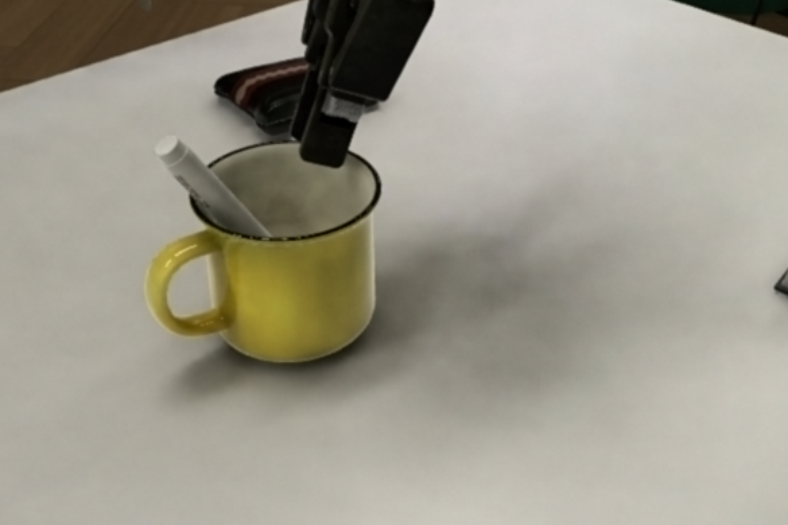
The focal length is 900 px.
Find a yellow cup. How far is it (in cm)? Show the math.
Location: (306, 296)
Opposite edges: (246, 355), (291, 140)
Apparent size = √((291 − 246)² + (355 − 140)²) = 220 px
True size ≈ 12.0 cm
Distance = focal length × true size ÷ apparent size = 900 × 12.0 ÷ 220 = 49.1 cm
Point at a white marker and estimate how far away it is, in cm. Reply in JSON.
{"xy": [190, 170], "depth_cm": 42.2}
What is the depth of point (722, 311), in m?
0.546
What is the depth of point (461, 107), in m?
0.745
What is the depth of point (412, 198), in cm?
62.3
